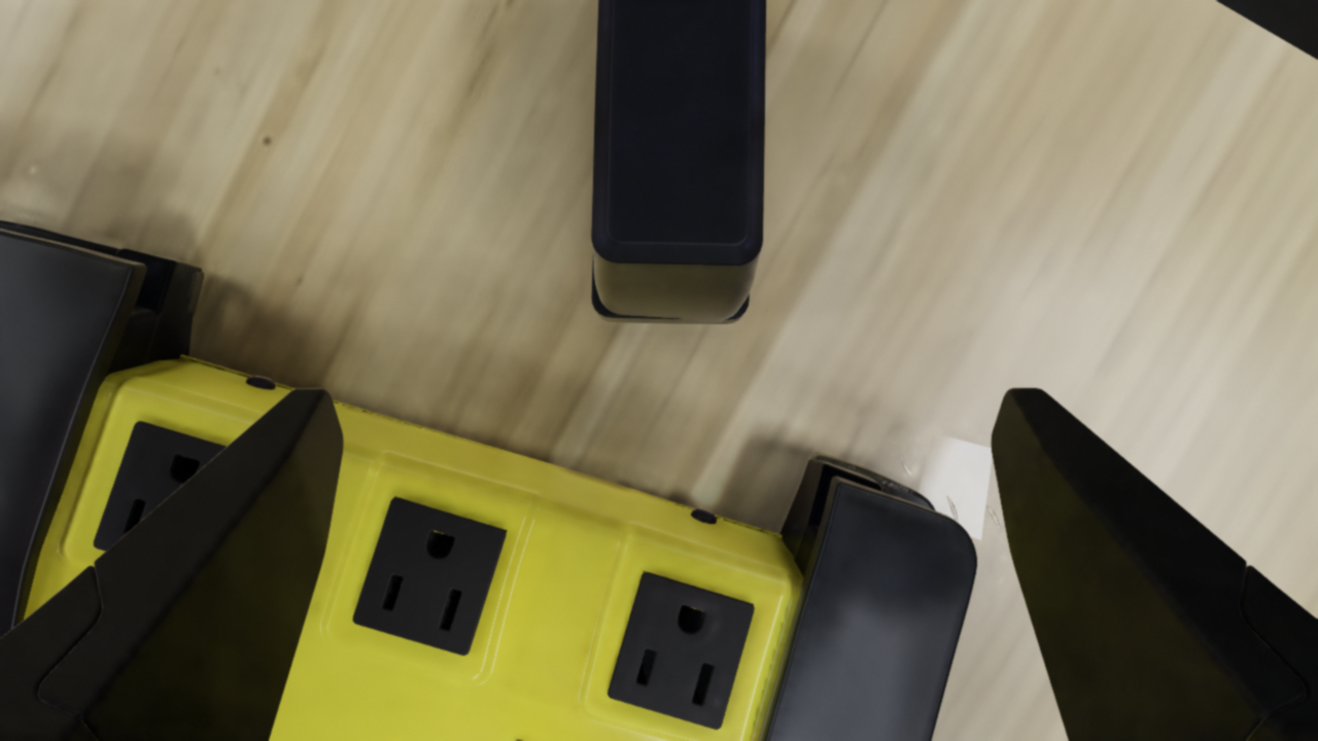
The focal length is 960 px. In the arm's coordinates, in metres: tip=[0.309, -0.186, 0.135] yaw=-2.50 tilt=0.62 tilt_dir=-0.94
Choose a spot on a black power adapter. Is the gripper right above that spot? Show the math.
Black power adapter: pixel (671, 70)
Where the gripper would land: (660, 344)
Gap right in the picture ~ 0.001 m
Gap up in the picture ~ 0.054 m
Picture right, in the arm's axes = (cos(yaw), sin(yaw)) = (cos(-2.50), sin(-2.50)) = (-0.801, -0.598)
Picture up, in the arm's axes = (-sin(yaw), cos(yaw)) = (0.598, -0.801)
Move = gap right * picture right + gap up * picture up = 0.001 * (-0.801, -0.598) + 0.054 * (0.598, -0.801) = (0.031, -0.044) m
Goal = tip + move = (0.309, -0.186) + (0.031, -0.044) = (0.340, -0.230) m
Distance to move = sqrt(0.031**2 + (-0.044)**2) = 0.054 m
Lined up (within 0.02 m)? 0.054 >= 0.02, so no
